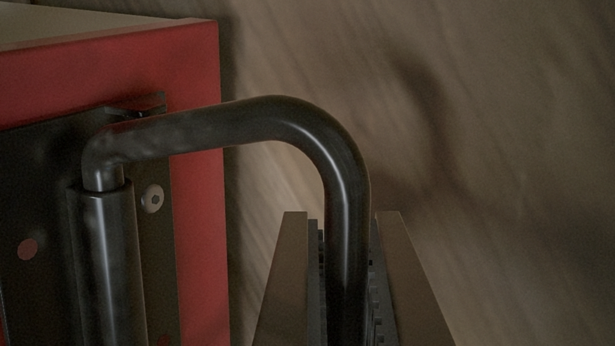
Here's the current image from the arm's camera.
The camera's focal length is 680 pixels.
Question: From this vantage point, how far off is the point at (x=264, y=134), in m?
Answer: 0.115 metres

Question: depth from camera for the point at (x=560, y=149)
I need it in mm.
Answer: 140 millimetres

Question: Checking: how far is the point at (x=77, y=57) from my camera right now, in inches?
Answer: 5.3 inches

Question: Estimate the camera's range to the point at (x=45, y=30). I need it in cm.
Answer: 15.4 centimetres

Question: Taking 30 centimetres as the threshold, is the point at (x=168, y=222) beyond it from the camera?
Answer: no

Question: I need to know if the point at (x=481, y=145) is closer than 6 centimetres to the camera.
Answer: no

